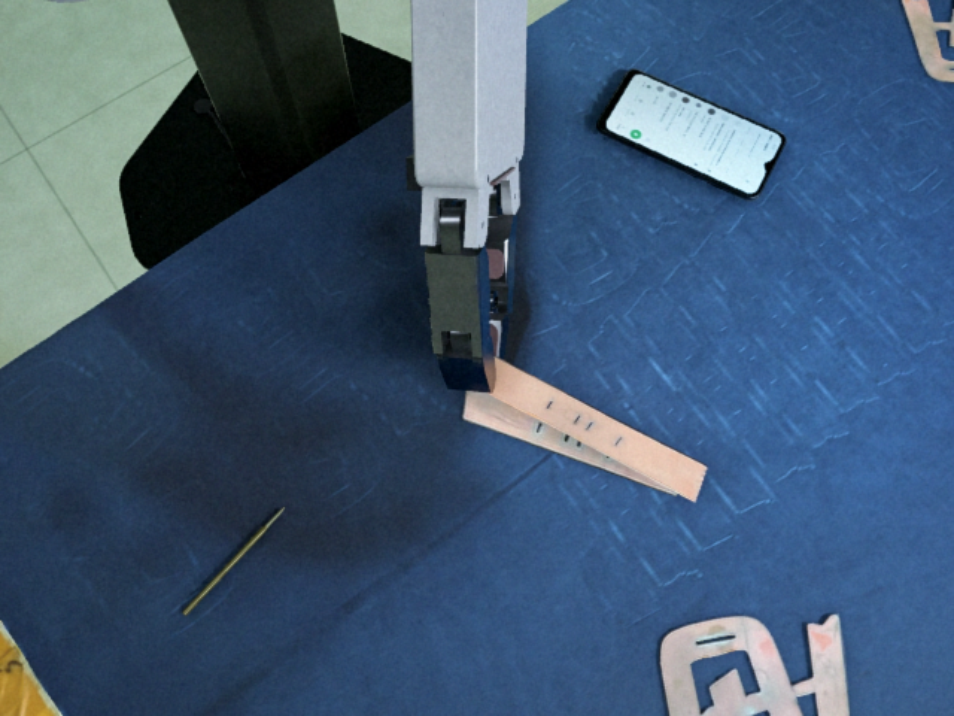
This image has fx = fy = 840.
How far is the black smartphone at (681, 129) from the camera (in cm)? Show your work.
Physical size ≈ 15.7 cm
Opposite edges: (611, 97), (772, 170)
Size in pixels = √((772 − 611)² + (170 − 97)²) = 177 px
Depth = focal length × physical size / size in pixels = 840 × 15.7 / 177 = 74.5 cm
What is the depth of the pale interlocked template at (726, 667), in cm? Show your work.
Physical size ≈ 13.3 cm
Opposite edges: (660, 669), (846, 664)
Size in pixels = √((846 − 660)² + (669 − 664)²) = 186 px
Depth = focal length × physical size / size in pixels = 840 × 13.3 / 186 = 60.1 cm
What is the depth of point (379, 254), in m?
0.72
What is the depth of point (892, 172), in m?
0.76
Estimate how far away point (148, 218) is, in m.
1.30
